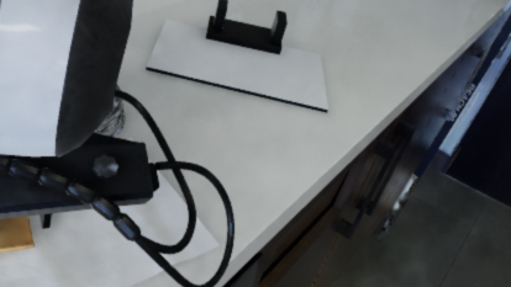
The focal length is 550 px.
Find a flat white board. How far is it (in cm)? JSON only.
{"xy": [190, 51], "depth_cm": 86.1}
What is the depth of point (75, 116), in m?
0.222
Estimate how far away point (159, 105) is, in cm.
73.1
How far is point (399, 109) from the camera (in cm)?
88.4
